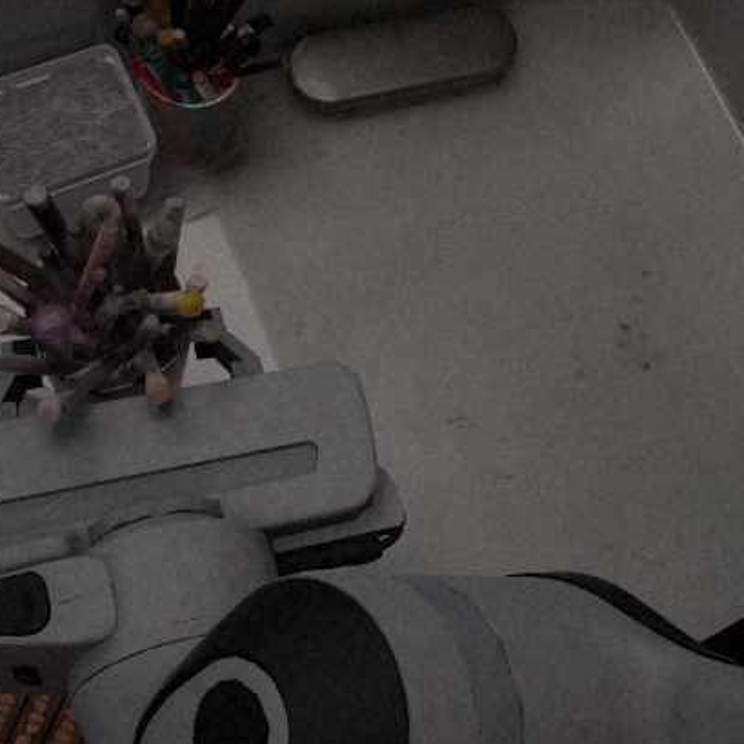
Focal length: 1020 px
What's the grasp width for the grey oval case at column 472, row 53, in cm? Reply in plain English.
I'd say 6.4 centimetres.
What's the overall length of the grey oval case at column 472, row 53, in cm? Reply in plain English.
close to 17.5 centimetres
